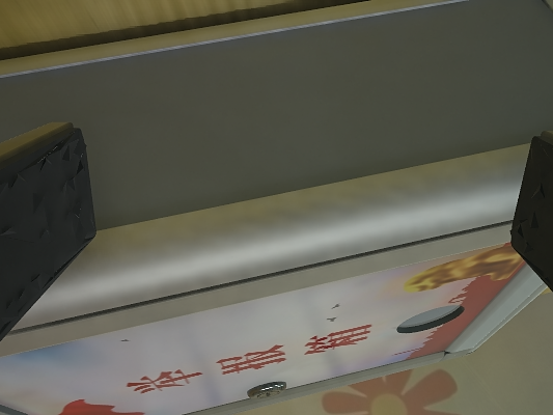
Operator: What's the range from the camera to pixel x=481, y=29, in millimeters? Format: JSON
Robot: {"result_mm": 166}
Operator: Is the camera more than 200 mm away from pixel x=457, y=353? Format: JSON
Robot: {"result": true}
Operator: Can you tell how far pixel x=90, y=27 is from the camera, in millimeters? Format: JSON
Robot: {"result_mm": 169}
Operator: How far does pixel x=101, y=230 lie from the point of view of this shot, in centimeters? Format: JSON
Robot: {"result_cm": 12.6}
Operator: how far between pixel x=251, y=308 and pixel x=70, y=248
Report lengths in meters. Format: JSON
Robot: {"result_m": 0.082}
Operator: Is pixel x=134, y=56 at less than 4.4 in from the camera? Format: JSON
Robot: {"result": false}
